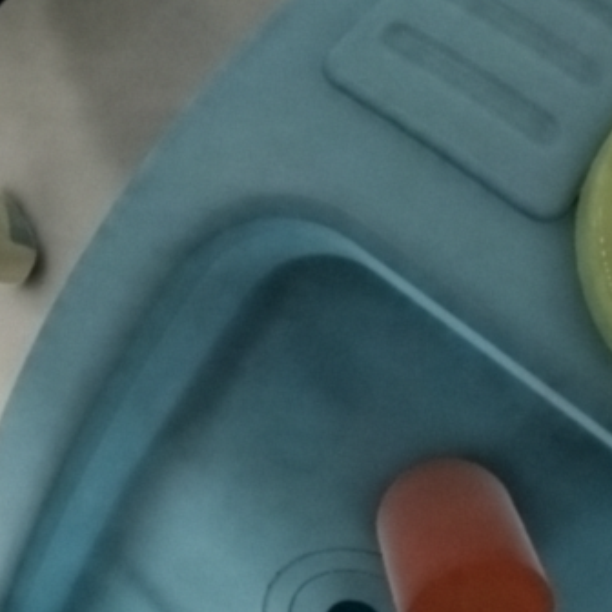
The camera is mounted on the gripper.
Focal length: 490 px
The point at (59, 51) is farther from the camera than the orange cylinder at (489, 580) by 14.6 centimetres.
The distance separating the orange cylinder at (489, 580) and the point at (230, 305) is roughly 8.9 centimetres.
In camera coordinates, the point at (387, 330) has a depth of 13.5 centimetres.
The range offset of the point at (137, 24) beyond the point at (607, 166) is 14.8 centimetres.
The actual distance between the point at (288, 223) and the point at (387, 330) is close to 5.5 centimetres.
